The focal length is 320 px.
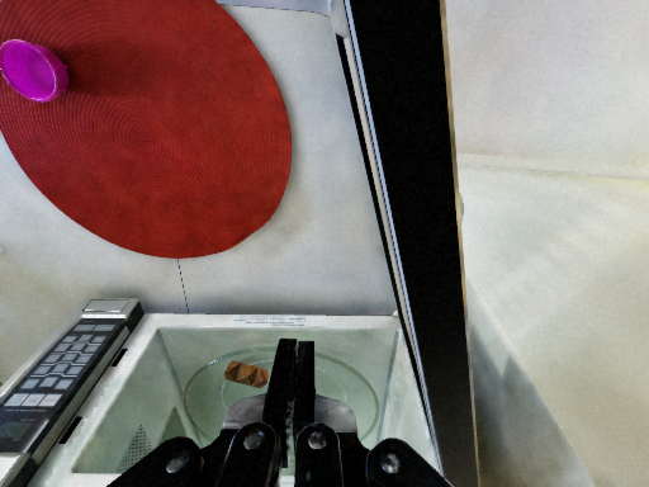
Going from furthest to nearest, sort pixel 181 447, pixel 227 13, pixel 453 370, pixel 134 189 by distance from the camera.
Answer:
pixel 134 189
pixel 227 13
pixel 453 370
pixel 181 447

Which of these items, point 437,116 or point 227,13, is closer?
point 437,116

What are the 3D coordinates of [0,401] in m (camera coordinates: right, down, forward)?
(-0.384, 0.187, 0.378)

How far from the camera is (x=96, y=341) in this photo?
456 millimetres

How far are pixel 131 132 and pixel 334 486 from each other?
46.6 cm

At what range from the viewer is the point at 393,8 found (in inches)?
4.03

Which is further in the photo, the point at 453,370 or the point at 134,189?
the point at 134,189

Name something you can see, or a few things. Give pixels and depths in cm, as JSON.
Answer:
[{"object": "magenta cup", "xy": [33, 67], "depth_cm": 37.0}]

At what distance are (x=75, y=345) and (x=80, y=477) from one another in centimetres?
17.8

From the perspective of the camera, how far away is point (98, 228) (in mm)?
486

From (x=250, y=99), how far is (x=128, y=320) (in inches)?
15.19

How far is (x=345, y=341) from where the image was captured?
1.778 feet

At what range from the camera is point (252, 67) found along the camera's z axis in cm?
37.2

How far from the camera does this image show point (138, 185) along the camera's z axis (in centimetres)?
44.9

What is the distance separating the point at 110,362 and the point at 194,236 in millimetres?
215

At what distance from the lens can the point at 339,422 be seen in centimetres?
9.5

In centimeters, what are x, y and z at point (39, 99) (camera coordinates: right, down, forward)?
(-32.1, -16.2, 36.0)

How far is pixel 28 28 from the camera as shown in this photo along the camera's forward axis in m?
0.353
